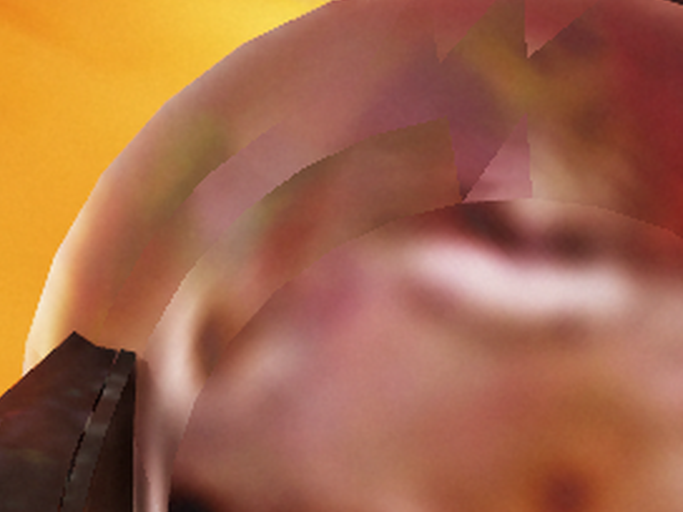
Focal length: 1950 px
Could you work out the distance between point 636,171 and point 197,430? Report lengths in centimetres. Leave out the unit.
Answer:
3.0
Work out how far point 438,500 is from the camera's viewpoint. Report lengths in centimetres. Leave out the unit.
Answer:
11.0
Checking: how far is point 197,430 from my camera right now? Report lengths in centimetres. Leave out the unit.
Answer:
11.3
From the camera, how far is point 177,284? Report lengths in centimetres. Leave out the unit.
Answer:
11.9
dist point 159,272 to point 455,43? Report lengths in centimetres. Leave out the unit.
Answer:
2.3
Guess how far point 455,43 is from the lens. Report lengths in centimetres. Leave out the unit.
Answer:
12.0
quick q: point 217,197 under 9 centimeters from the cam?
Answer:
No
